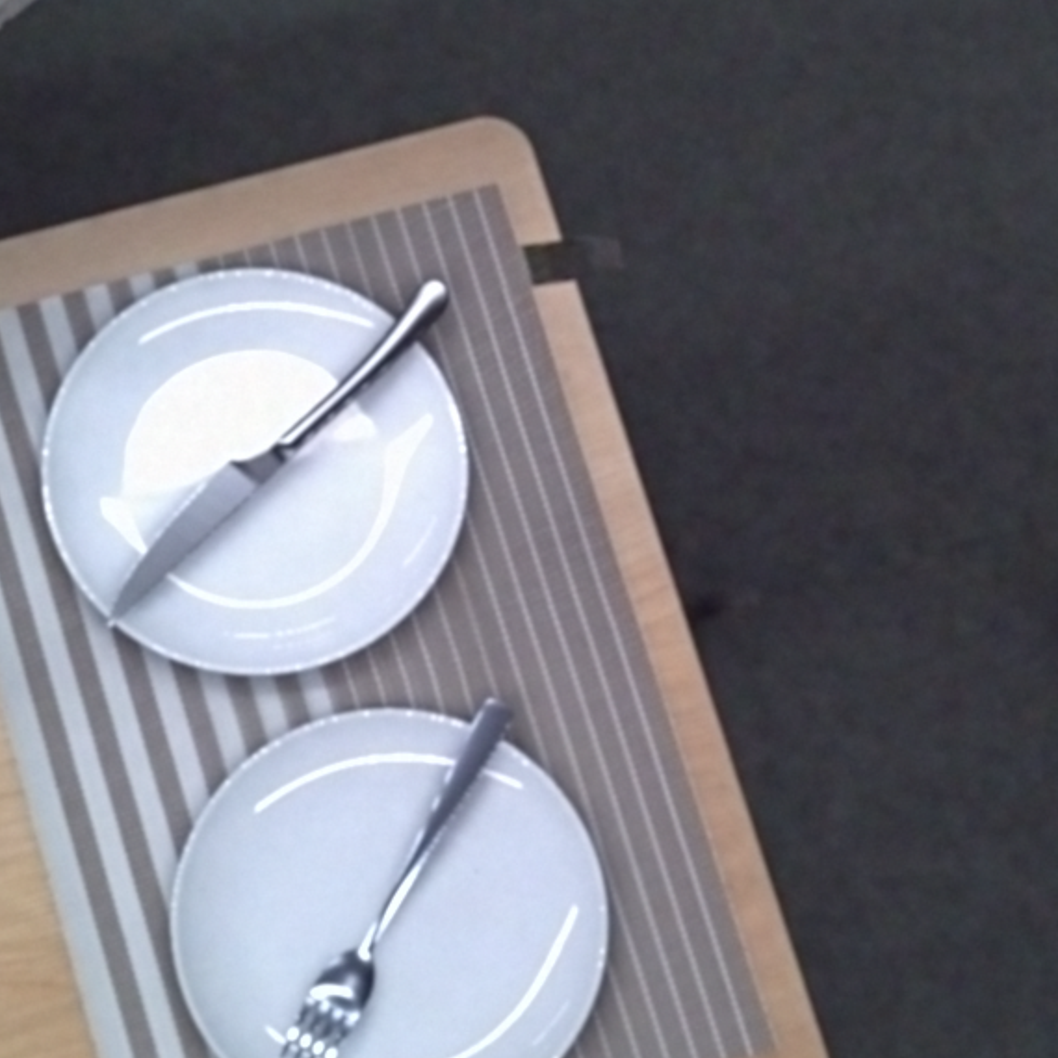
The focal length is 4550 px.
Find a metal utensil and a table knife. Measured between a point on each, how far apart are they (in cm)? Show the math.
Metal utensil: at (355, 971), depth ≈ 209.0 cm
Table knife: at (190, 516), depth ≈ 214.1 cm
Gap across the image ≈ 22.3 cm
Depth gap = 214.1 - 209.0 = 5.1 cm
Total distance = sqrt(gap across the image^2 + depth gap^2) = sqrt(22.3^2 + 5.1^2) = 22.9 cm
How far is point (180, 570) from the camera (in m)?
2.148
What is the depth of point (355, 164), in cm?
222.8
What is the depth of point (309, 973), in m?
2.095
